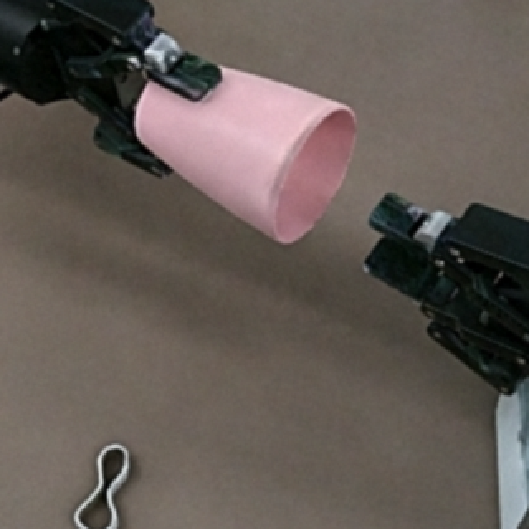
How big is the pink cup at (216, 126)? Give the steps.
Physical size ≈ 12.3 cm
Endpoints: (143, 89), (338, 187)
Size in pixels = √((338 - 143)² + (187 - 89)²) = 218 px
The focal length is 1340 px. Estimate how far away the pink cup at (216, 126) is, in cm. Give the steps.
Distance from the camera = focal length × physical size / size in pixels = 1340 × 12.3 / 218 = 75.6 cm
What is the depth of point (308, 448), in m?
0.97
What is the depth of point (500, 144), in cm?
108.8
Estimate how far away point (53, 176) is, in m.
1.10
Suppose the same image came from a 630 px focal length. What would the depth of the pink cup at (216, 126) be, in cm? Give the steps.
Distance from the camera = focal length × physical size / size in pixels = 630 × 12.3 / 218 = 35.5 cm
